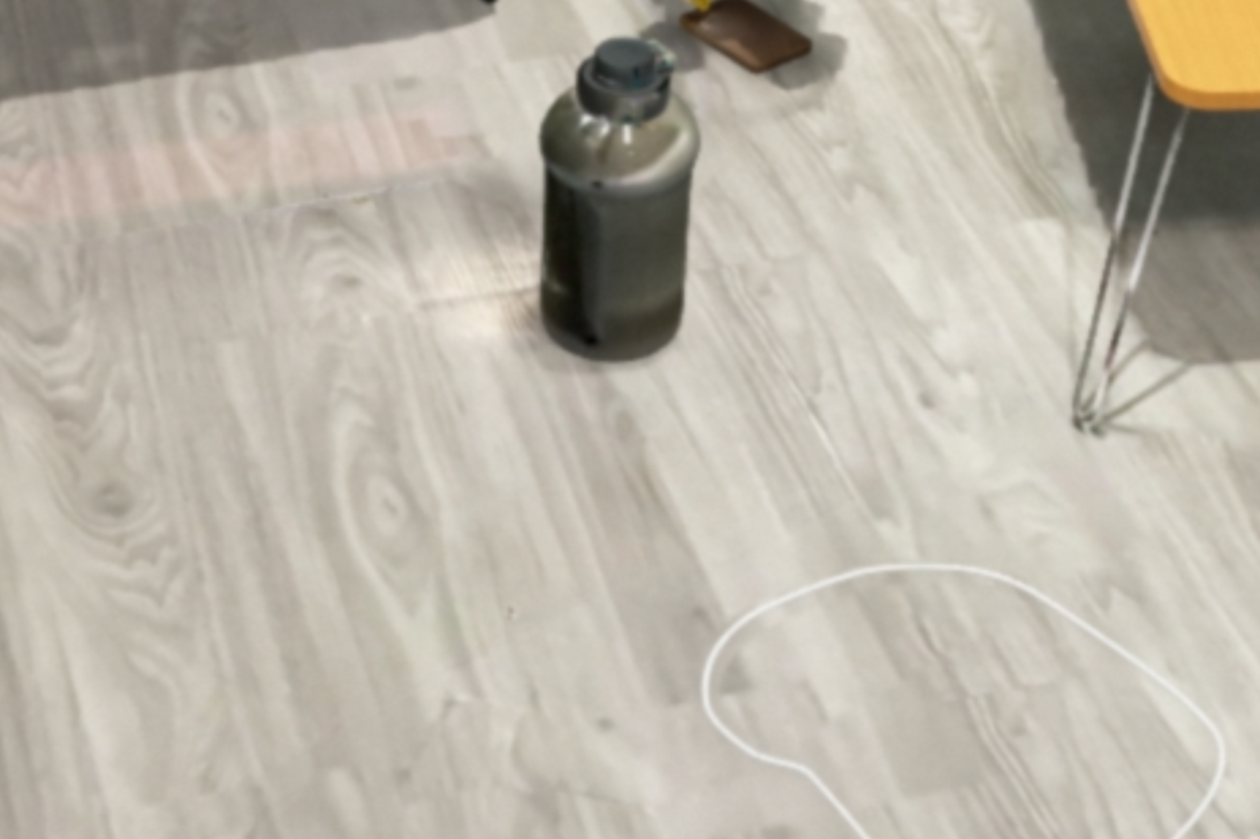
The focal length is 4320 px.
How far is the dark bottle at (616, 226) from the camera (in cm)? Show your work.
Physical size: about 10.2 cm
Edge pixels: (543, 224), (689, 228)
Size in the image = sqrt((689 - 543)^2 + (228 - 224)^2) = 146 px
Distance from the camera = focal length * physical size / size in the image = 4320 * 10.2 / 146 = 301.8 cm
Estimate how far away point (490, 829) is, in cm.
263.2
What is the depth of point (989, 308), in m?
3.15
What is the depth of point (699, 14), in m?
3.45
